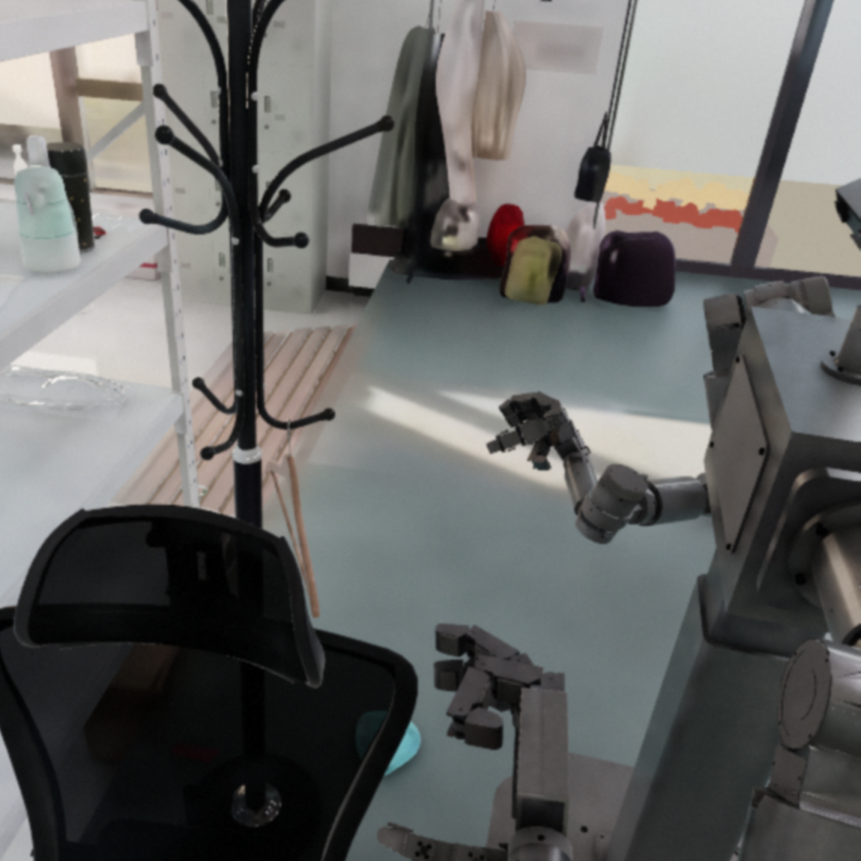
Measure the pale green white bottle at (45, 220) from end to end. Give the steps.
True size: about 24.0 cm
Endpoints: (33, 135), (53, 273)
Size in pixels = sqrt((53 - 33)^2 + (273 - 135)^2) = 139 px
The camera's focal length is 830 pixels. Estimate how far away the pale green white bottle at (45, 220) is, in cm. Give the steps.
Depth = focal length * true size / size in pixels = 830 * 24.0 / 139 = 143.3 cm
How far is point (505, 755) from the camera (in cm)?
210.0
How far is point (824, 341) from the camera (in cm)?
92.5
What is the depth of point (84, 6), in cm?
142.5
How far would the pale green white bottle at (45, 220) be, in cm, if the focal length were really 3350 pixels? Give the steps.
Depth = focal length * true size / size in pixels = 3350 * 24.0 / 139 = 578.4 cm
